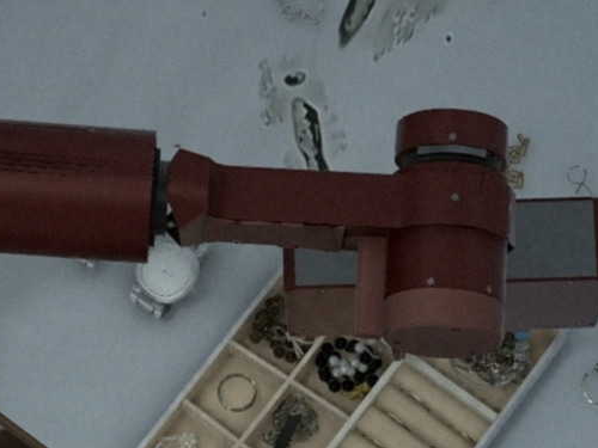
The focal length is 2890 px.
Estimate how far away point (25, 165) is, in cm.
125.9
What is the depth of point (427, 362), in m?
1.639
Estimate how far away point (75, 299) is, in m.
1.655
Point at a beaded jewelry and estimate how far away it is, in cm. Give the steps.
Position in the image: (367, 354)
Endpoints: (334, 393), (359, 343)
Apparent span = √((359 − 334)² + (393 − 343)²) = 56 px
Actual span ≈ 3.1 cm
Depth = focal length × actual span ÷ apparent span = 2890 × 3.1 ÷ 56 = 160.0 cm
